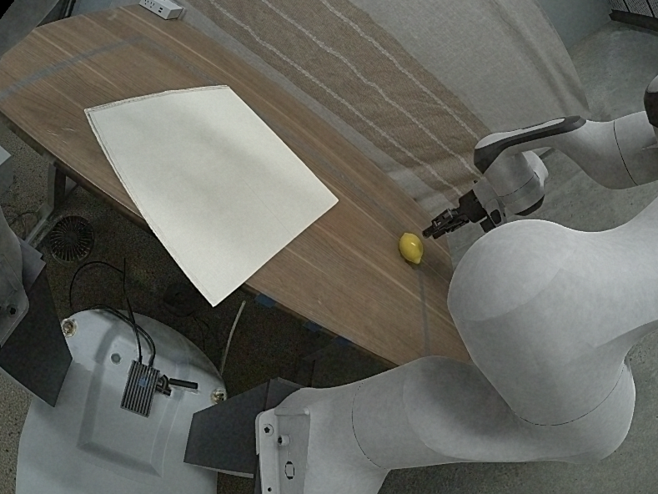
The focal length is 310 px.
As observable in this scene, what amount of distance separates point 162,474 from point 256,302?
3.230 feet

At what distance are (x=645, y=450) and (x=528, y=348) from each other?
0.62 m

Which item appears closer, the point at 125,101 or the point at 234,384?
the point at 125,101

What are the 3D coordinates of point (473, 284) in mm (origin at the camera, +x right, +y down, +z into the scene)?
(81, 20, 157)

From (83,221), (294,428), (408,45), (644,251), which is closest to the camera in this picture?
(644,251)

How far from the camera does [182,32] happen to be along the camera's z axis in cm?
72.8

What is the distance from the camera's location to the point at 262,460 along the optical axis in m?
0.30

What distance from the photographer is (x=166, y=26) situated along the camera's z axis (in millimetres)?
690

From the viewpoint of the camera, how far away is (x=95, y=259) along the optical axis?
102.5 cm

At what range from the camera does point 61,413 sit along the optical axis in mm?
452

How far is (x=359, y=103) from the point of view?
0.94m

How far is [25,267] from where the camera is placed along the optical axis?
0.23 metres

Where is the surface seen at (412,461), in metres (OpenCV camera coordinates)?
(0.071, 0.191, 0.218)

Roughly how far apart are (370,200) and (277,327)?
87.8 cm

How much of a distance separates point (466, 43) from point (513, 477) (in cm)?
120.7

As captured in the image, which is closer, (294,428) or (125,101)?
(294,428)

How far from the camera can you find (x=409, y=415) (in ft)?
0.71
